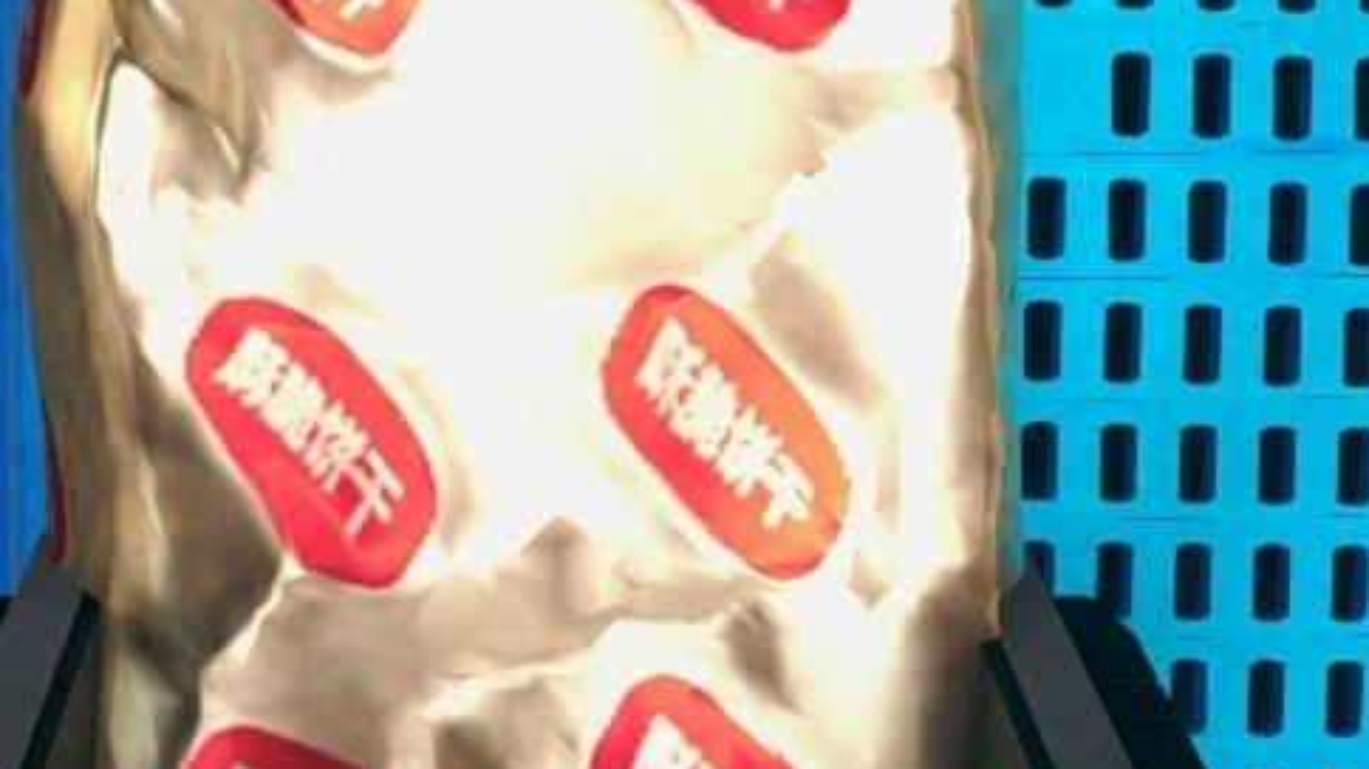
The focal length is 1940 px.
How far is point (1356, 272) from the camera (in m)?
0.18
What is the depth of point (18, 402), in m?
0.19
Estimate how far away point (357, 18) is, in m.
0.13
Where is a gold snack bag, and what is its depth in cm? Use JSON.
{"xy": [366, 29], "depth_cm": 13.3}
